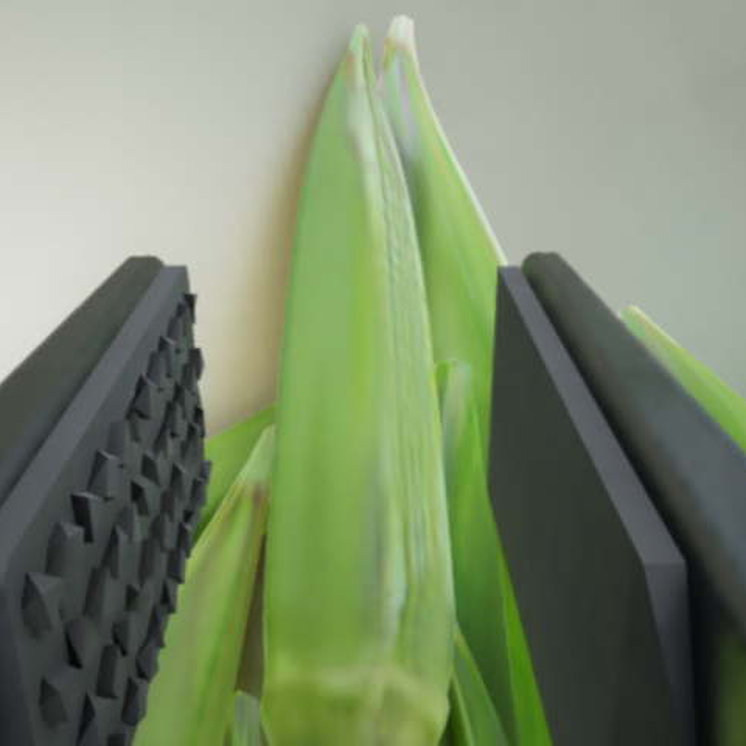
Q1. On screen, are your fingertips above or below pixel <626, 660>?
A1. above

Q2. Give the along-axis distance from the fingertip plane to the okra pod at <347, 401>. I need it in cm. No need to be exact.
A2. 2 cm

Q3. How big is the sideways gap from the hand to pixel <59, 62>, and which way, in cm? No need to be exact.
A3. left by 5 cm

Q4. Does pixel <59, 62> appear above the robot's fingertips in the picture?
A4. yes

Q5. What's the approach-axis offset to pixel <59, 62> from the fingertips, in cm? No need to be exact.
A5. 7 cm

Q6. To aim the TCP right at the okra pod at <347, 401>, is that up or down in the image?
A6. down

